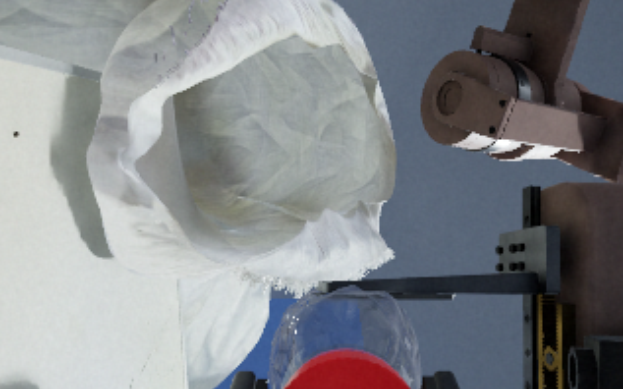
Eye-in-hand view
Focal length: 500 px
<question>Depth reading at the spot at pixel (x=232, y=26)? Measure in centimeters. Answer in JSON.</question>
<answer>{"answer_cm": 47.3}</answer>
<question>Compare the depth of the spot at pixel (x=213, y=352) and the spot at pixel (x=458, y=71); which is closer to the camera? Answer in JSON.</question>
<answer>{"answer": "spot at pixel (x=458, y=71)"}</answer>
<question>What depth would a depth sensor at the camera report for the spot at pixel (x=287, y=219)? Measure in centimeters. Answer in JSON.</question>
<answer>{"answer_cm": 72.7}</answer>
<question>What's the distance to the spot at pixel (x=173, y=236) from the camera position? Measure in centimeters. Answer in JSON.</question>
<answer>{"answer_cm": 42.0}</answer>
